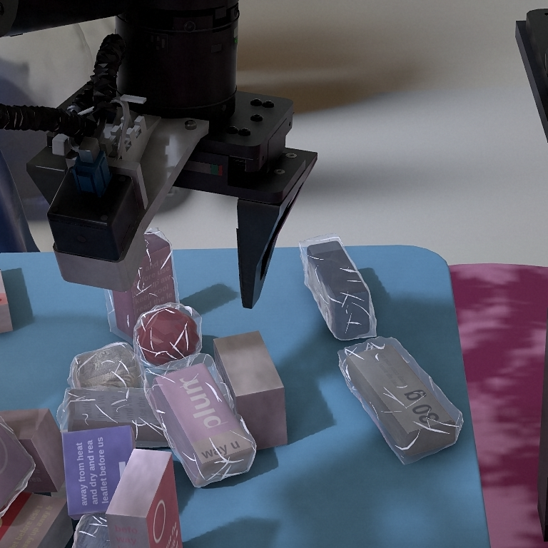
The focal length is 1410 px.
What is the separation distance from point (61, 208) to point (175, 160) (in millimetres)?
65

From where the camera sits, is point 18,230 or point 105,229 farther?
point 18,230

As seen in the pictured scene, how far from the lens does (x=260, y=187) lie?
648mm

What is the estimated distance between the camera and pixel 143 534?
64.2 cm

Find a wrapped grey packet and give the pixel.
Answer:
(401, 406)

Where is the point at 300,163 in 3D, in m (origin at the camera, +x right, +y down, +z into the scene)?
(0.013, -0.053, 0.674)

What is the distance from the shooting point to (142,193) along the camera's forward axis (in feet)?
1.989

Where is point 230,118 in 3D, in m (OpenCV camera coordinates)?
(-0.021, -0.073, 0.665)

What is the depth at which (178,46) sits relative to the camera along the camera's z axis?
2.073 ft

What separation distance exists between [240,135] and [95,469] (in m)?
0.192

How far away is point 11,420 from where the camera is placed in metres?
0.739

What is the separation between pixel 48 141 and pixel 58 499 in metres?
0.182

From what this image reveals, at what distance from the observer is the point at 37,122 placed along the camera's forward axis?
555mm

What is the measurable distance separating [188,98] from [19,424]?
0.668ft

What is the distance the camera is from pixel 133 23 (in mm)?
634

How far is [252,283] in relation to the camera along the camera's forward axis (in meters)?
0.692

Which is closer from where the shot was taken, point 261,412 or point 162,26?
point 162,26

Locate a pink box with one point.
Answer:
(224,441)

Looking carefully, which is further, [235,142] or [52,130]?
[235,142]
